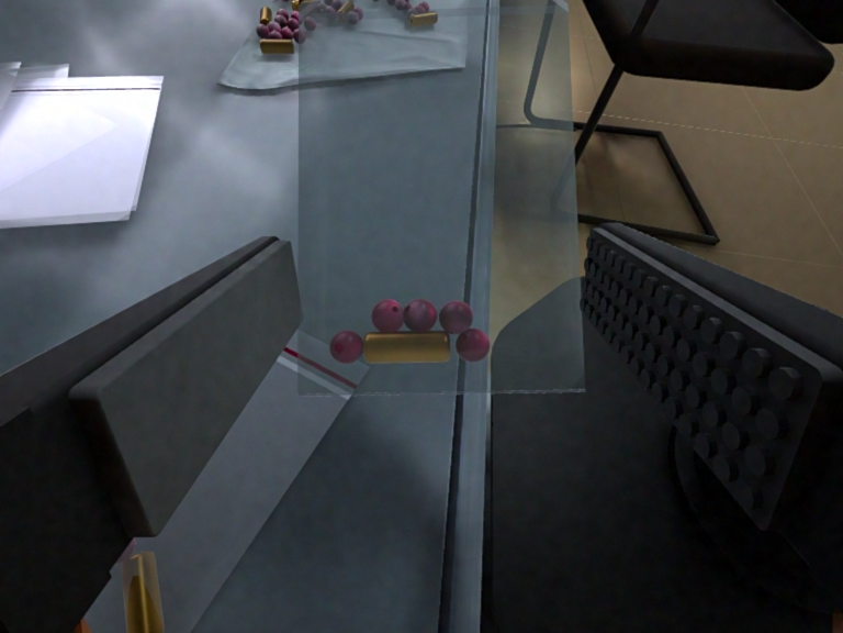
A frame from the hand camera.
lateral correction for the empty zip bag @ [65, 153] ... left
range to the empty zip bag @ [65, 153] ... 192 millimeters
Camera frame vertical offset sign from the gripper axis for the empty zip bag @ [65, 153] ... up
